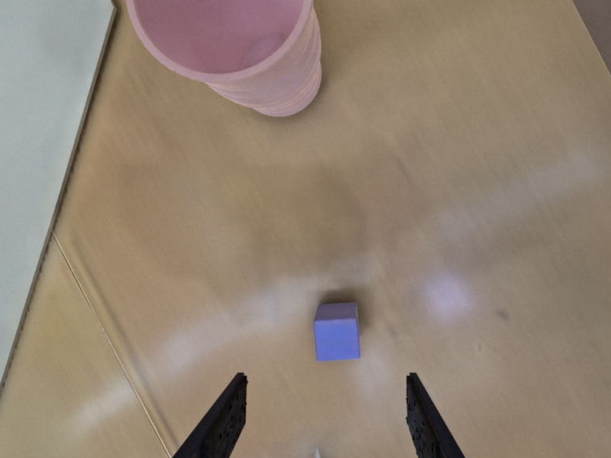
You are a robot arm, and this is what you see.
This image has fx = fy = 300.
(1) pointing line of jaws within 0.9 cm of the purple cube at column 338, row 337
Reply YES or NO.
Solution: NO.
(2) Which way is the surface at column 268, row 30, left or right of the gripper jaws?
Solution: Left.
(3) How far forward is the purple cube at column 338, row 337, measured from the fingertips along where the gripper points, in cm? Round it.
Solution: 3 cm.
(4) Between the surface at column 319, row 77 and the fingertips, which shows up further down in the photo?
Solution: The fingertips.
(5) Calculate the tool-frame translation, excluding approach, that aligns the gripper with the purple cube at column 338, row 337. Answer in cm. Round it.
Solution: Right: 1 cm, up: 2 cm.
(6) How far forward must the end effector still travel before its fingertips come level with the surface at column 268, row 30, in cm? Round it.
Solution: 3 cm.
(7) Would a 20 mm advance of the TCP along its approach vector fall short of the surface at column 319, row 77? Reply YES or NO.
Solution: YES.
